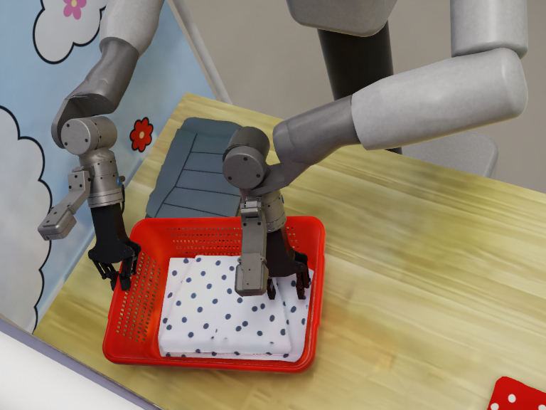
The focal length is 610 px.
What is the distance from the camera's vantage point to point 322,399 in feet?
3.118

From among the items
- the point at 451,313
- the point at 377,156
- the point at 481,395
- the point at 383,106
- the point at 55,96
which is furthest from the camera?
the point at 377,156

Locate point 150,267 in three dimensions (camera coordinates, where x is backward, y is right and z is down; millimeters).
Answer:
(-1092, -221, 113)

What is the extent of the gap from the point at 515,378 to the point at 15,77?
904mm

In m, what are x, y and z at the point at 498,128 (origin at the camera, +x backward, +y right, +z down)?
(-1.977, 0.734, -0.249)

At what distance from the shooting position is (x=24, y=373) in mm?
139

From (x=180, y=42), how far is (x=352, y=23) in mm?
492

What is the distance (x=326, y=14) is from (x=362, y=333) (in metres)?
0.528

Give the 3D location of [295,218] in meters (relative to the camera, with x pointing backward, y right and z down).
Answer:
(-0.998, 0.037, 0.023)

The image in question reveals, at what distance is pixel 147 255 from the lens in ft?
3.575

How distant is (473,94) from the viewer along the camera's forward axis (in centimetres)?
66.5

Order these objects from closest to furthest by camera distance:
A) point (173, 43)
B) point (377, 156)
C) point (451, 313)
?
point (451, 313), point (377, 156), point (173, 43)

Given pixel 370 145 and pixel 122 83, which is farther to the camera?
pixel 122 83

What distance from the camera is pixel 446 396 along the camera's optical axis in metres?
0.909

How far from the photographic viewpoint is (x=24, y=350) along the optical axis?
0.147m

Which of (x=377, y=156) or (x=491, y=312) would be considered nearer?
(x=491, y=312)

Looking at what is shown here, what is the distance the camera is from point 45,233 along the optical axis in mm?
887

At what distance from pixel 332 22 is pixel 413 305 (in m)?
0.487

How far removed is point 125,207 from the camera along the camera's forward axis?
1.237 meters

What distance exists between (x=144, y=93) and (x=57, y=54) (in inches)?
10.27

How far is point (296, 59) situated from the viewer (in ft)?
7.703

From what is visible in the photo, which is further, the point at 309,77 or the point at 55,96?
the point at 309,77

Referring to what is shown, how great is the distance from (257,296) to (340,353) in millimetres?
168
